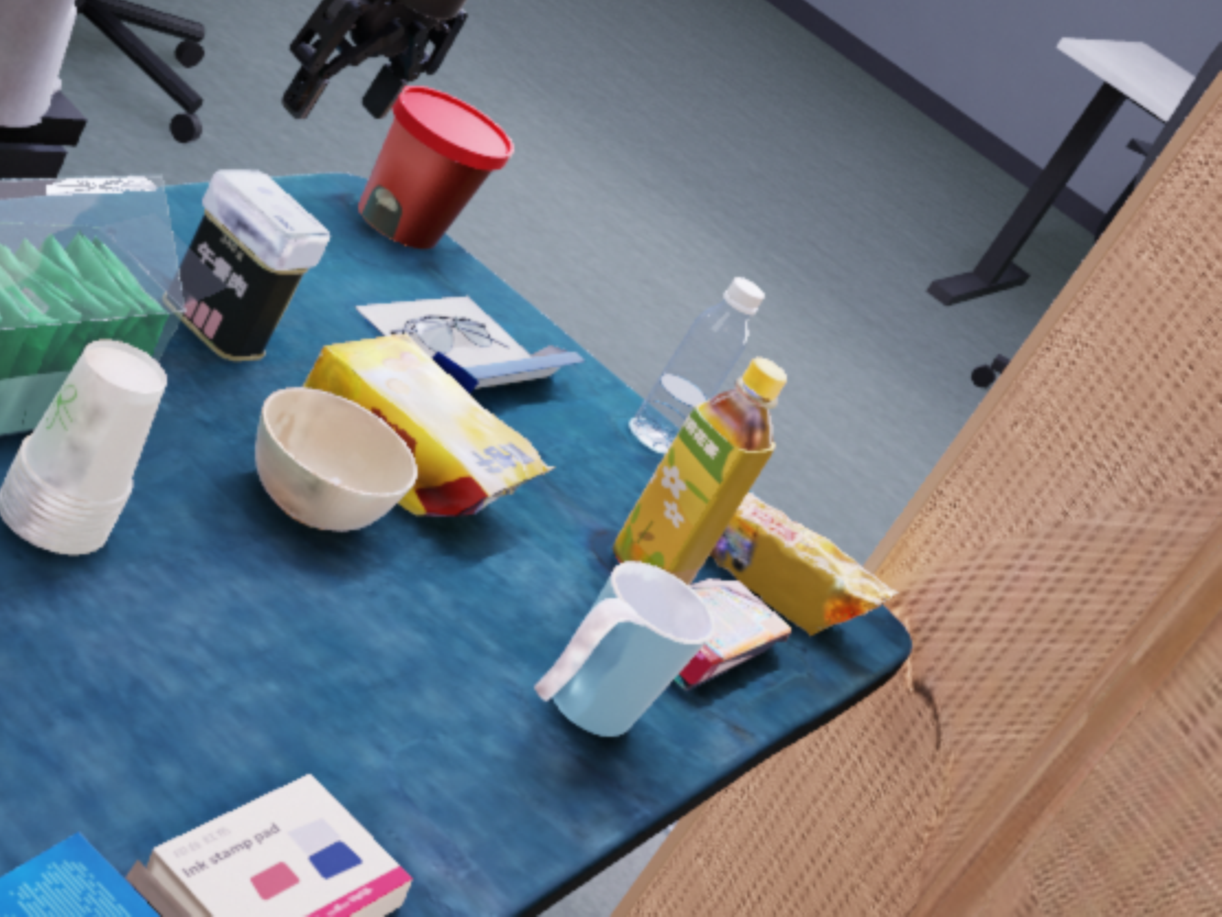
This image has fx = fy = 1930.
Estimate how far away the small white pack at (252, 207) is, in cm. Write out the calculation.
Physical size ≈ 10.2 cm
Edge pixels: (215, 174), (316, 264)
Size in pixels = sqrt((316 - 215)^2 + (264 - 174)^2) = 135 px
Depth = focal length * physical size / size in pixels = 1930 * 10.2 / 135 = 145.8 cm
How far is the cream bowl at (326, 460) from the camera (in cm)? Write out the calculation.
Physical size ≈ 11.0 cm
Edge pixels: (257, 427), (400, 499)
Size in pixels = sqrt((400 - 257)^2 + (499 - 427)^2) = 160 px
Depth = focal length * physical size / size in pixels = 1930 * 11.0 / 160 = 132.7 cm
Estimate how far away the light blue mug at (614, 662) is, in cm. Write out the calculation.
Physical size ≈ 12.0 cm
Edge pixels: (570, 718), (680, 580)
Size in pixels = sqrt((680 - 570)^2 + (718 - 580)^2) = 176 px
Depth = focal length * physical size / size in pixels = 1930 * 12.0 / 176 = 131.6 cm
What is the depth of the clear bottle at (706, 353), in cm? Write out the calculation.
Physical size ≈ 15.4 cm
Edge pixels: (648, 446), (739, 303)
Size in pixels = sqrt((739 - 648)^2 + (446 - 303)^2) = 169 px
Depth = focal length * physical size / size in pixels = 1930 * 15.4 / 169 = 175.9 cm
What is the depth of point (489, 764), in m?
1.226
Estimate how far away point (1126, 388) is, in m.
1.616
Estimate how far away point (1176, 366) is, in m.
1.564
